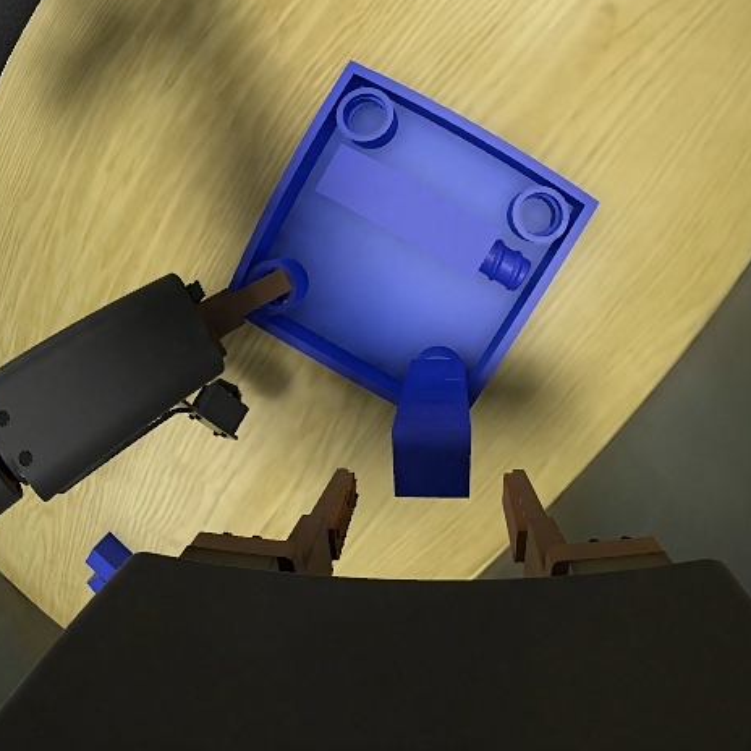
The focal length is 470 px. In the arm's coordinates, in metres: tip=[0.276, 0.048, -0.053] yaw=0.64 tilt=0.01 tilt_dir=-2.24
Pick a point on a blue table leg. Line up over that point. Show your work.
Blue table leg: at (420, 471)
Where the gripper would land: (431, 465)
Error right in the picture ≈ -0.005 m
Error up in the picture ≈ -0.003 m
Picture right, in the arm's axes = (cos(yaw), sin(yaw)) = (cos(0.64), sin(0.64)) = (0.802, 0.597)
Picture up, in the arm's axes = (-sin(yaw), cos(yaw)) = (-0.597, 0.802)
Move = error right · picture right + error up · picture up = -0.005 · (0.802, 0.597) + (-0.003) · (-0.597, 0.802) = (-0.002, -0.005) m
Goal = tip + move = (0.276, 0.048) + (-0.002, -0.005) = (0.274, 0.043) m
Length of the move = √((-0.002)² + (-0.005)²) = 0.005 m
Already lined up (within 0.02 m)? 0.005 < 0.02, so yes
